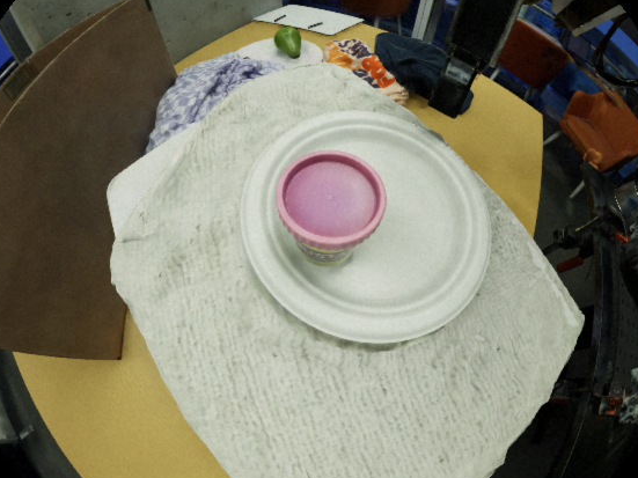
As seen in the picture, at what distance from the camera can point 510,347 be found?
0.138 m

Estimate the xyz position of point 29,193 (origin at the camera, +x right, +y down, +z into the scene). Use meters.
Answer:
(-0.260, -0.039, 0.129)

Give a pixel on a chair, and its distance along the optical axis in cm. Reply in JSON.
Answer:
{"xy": [586, 133], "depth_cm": 97.8}

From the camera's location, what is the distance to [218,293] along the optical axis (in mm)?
152

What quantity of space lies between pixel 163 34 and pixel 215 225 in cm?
66.0

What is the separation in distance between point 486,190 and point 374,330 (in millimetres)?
148

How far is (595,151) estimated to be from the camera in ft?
3.072

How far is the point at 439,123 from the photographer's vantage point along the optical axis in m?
0.434

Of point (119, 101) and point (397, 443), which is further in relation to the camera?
point (119, 101)

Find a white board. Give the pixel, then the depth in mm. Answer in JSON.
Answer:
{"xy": [305, 20], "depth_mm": 607}

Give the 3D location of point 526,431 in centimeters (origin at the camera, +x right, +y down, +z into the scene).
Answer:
(101.7, 94.6, 75.4)

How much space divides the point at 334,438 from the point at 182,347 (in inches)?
4.03

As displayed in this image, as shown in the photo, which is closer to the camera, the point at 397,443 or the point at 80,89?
the point at 397,443

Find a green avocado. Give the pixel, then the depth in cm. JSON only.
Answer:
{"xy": [284, 39], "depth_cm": 47.2}

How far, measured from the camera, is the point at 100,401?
23.3 cm

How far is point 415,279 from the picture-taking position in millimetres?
158

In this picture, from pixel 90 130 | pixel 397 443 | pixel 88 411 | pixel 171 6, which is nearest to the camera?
pixel 397 443

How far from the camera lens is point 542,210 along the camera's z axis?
1232 mm

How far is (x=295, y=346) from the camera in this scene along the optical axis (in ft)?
0.466

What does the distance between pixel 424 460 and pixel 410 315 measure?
9.7 cm
